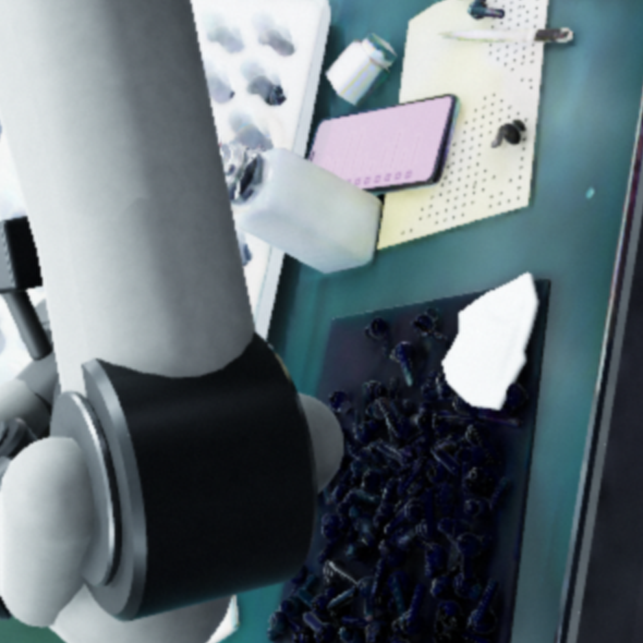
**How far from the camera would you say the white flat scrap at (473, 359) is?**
The white flat scrap at (473, 359) sits 94.3 centimetres from the camera.

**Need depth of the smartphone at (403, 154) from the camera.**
Relative to the camera, the smartphone at (403, 154) sits at a depth of 108.8 centimetres.

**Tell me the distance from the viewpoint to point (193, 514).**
The camera's distance to point (193, 514) comes out to 43.8 centimetres.

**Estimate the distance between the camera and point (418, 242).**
The estimated depth of point (418, 242) from the camera is 105.6 centimetres.

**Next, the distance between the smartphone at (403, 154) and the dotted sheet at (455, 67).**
Measured point to point, the smartphone at (403, 154) and the dotted sheet at (455, 67) are 7.9 centimetres apart.

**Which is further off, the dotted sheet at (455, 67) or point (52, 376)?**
Between the dotted sheet at (455, 67) and point (52, 376), the more distant from the lens is the dotted sheet at (455, 67).

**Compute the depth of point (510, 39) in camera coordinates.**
From the viewpoint of this photo, point (510, 39) is 105.2 centimetres away.

